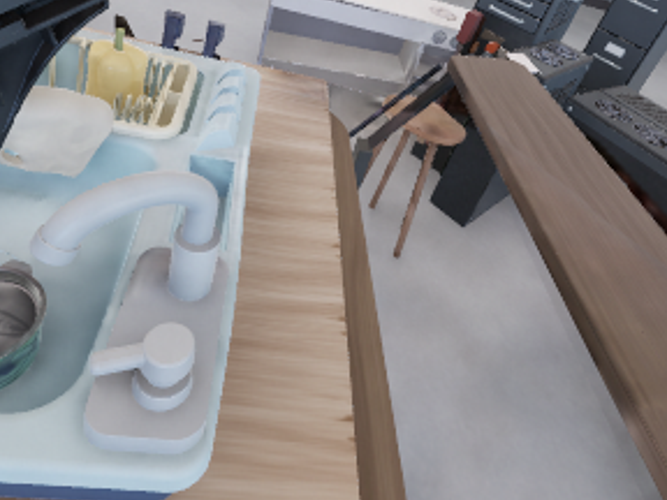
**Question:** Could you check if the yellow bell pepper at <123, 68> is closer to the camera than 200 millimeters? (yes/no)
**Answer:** no

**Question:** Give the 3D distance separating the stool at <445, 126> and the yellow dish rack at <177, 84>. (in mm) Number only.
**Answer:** 935

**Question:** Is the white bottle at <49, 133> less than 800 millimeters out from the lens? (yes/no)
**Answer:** yes

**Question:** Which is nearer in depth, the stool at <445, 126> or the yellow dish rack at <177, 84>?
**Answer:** yellow dish rack

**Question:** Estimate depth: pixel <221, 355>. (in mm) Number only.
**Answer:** 306

